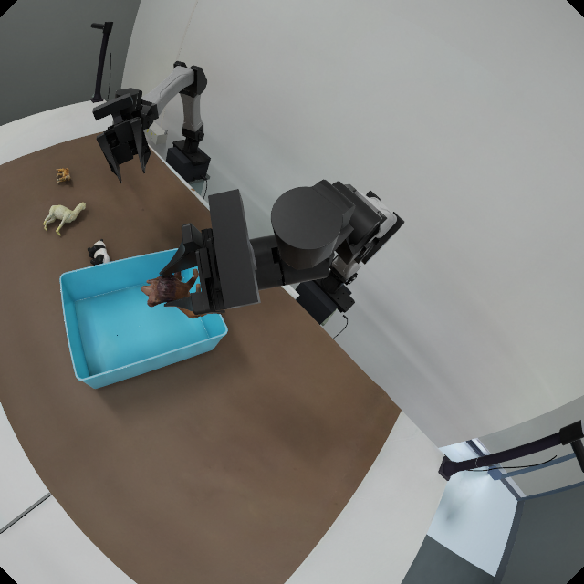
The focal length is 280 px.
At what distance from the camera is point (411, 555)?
473mm

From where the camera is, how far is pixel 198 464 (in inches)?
18.30

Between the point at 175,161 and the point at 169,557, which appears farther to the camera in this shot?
the point at 175,161

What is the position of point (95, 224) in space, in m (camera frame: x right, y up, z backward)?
(-0.577, 0.197, -0.652)

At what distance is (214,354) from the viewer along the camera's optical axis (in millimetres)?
620

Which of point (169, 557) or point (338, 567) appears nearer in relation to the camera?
point (169, 557)

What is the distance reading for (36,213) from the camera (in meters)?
0.567

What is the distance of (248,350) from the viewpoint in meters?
0.664

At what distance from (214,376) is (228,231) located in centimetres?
47.4

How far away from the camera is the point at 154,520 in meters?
0.356

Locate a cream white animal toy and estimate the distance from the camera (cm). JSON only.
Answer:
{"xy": [61, 212], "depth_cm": 57.2}

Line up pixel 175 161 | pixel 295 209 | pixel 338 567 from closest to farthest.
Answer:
1. pixel 295 209
2. pixel 338 567
3. pixel 175 161

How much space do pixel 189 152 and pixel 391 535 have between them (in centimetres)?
149.3

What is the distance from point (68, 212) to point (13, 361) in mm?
438

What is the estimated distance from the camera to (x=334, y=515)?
1.633ft

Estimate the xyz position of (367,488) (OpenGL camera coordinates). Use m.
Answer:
(0.194, -0.506, -0.568)

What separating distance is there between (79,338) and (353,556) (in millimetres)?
823

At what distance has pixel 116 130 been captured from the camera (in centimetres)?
43.8
